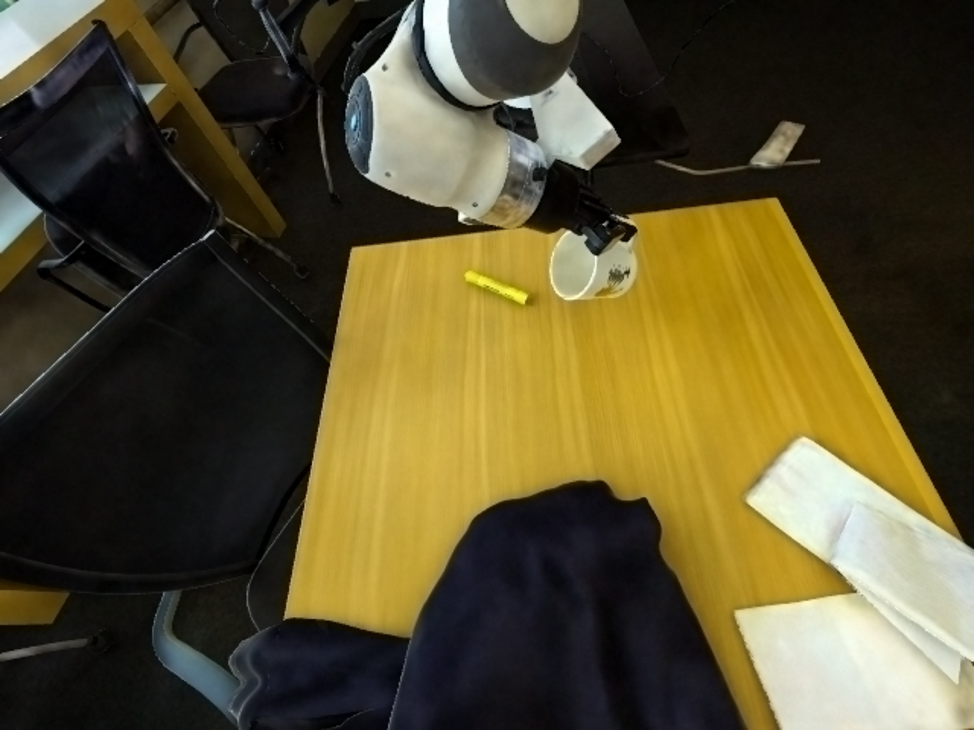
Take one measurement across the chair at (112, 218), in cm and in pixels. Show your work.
True size ≈ 48.9 cm
Endpoints: (41, 278), (181, 162)
Size in the image = √((181 − 41)² + (278 − 162)²) = 182 px
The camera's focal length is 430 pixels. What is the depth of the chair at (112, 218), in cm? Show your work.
Depth = focal length × true size ÷ size in the image = 430 × 48.9 ÷ 182 = 115.5 cm
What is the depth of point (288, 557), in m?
0.794
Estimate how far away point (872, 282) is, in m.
1.468
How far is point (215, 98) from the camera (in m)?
1.747
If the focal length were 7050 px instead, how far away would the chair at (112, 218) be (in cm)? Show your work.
Depth = focal length × true size ÷ size in the image = 7050 × 48.9 ÷ 182 = 1894.2 cm
